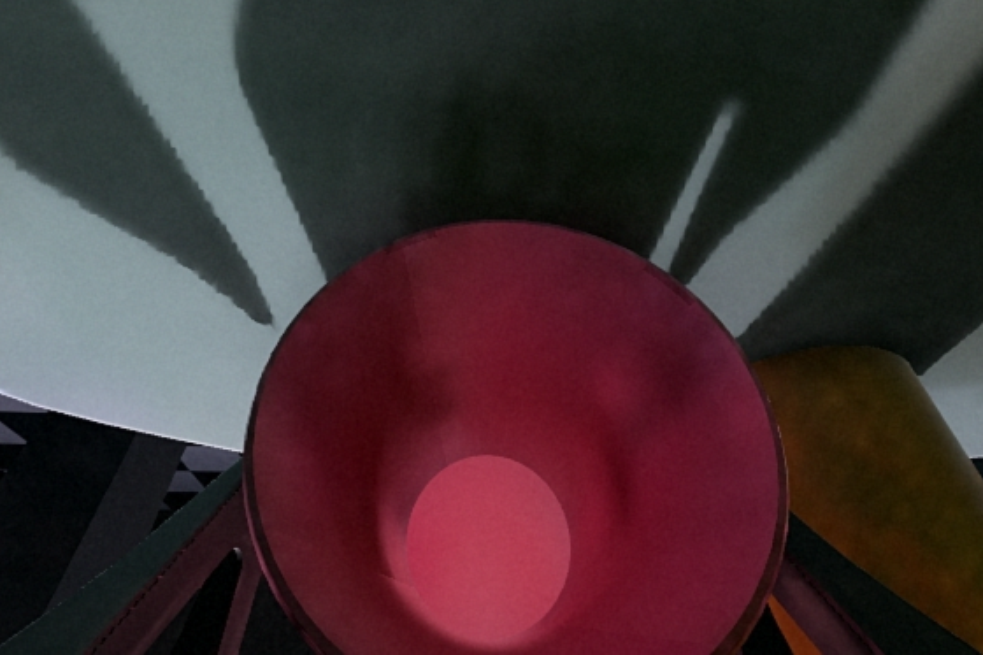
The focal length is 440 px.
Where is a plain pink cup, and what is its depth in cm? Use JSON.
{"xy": [650, 482], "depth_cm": 9.4}
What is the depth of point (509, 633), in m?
0.131
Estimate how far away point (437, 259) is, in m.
0.091
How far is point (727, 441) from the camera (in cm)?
7.0
